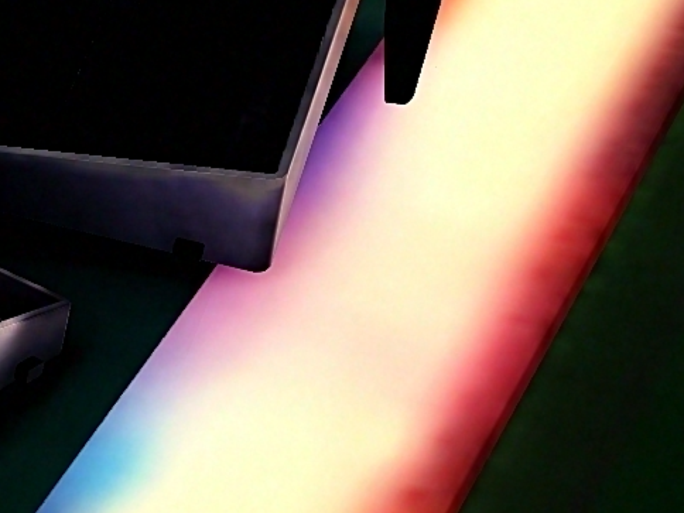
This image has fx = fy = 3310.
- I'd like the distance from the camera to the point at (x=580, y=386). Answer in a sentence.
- It's roughly 435 millimetres from the lens.
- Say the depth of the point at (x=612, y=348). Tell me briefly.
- Around 443 millimetres.
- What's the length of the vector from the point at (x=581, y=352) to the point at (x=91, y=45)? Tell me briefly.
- Estimated: 90 millimetres.
